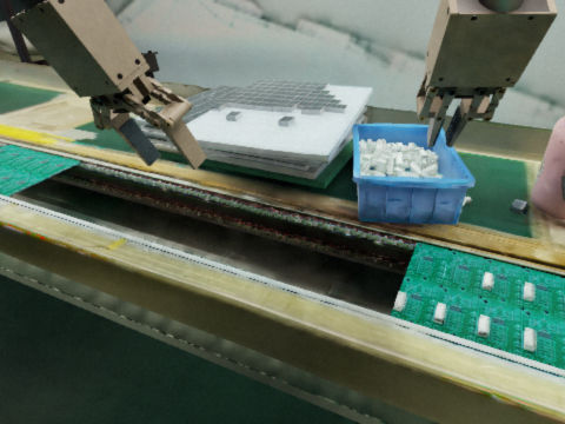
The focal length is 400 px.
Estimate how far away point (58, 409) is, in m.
1.067
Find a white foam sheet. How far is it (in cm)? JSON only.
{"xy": [260, 138], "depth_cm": 50.5}
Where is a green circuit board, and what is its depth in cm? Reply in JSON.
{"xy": [553, 339], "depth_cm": 33.9}
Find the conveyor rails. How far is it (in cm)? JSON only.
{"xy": [478, 390], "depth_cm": 29.3}
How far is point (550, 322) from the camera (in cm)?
35.6
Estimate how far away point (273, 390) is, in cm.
111.0
